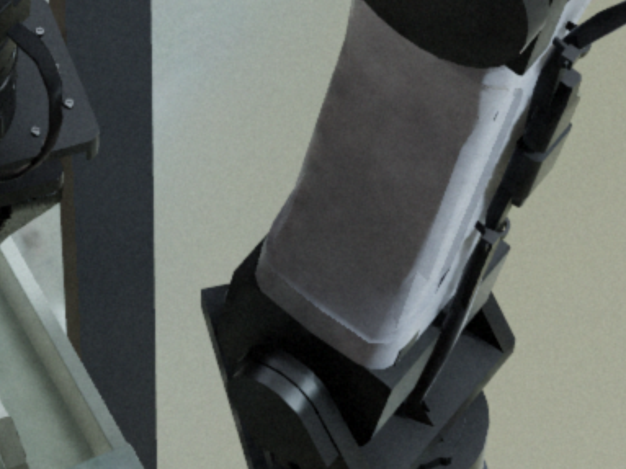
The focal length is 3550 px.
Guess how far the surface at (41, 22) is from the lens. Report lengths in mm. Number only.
1251
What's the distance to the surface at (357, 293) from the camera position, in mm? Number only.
1077
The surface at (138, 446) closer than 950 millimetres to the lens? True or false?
False
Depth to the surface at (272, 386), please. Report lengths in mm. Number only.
1114
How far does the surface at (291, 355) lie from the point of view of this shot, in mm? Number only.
1124
